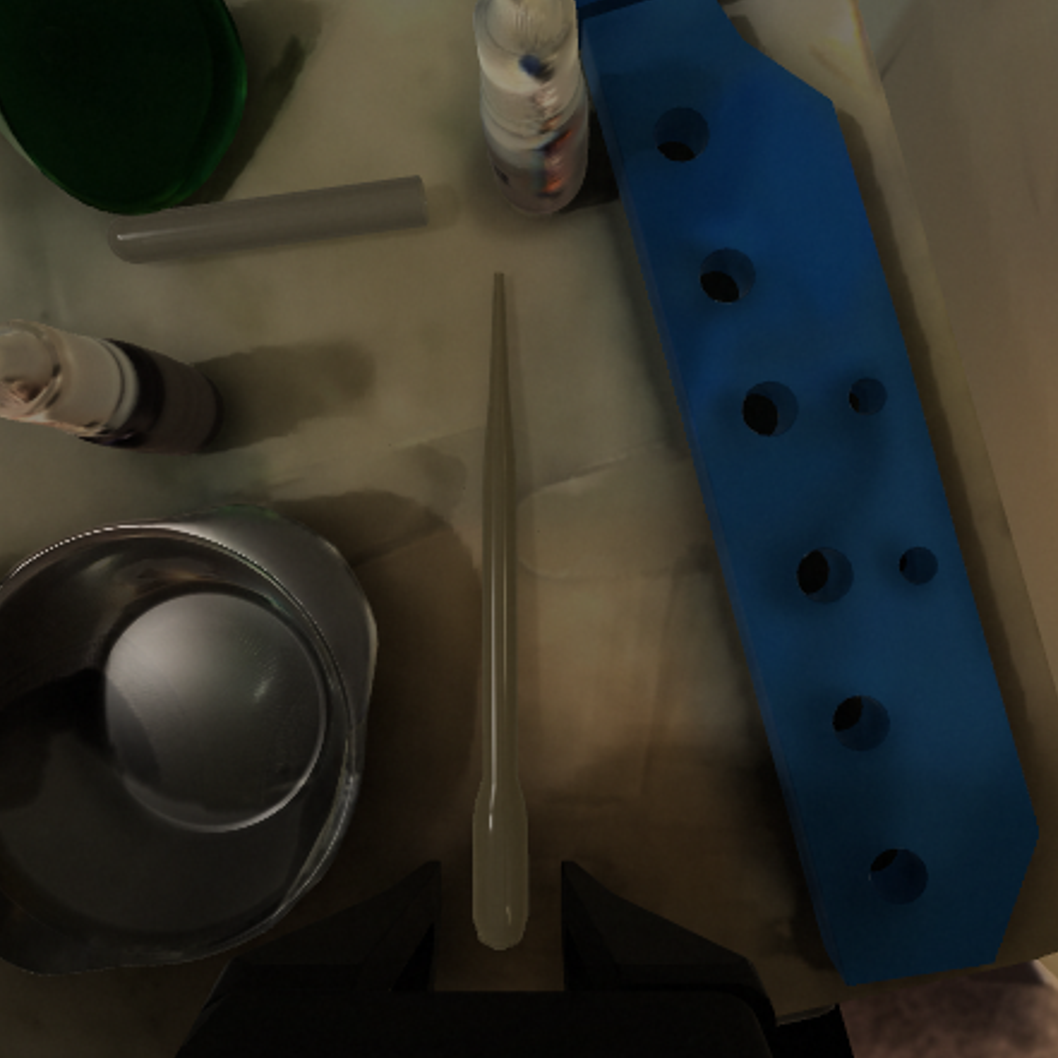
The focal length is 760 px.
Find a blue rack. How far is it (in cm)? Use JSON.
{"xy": [915, 694], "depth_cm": 15.9}
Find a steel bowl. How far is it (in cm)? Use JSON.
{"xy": [231, 644], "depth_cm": 18.4}
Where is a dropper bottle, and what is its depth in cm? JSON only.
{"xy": [524, 159], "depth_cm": 15.1}
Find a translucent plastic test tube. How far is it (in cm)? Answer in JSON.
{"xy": [250, 233], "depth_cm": 17.5}
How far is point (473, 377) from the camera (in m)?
0.181
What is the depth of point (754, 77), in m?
0.161
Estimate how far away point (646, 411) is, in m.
0.178
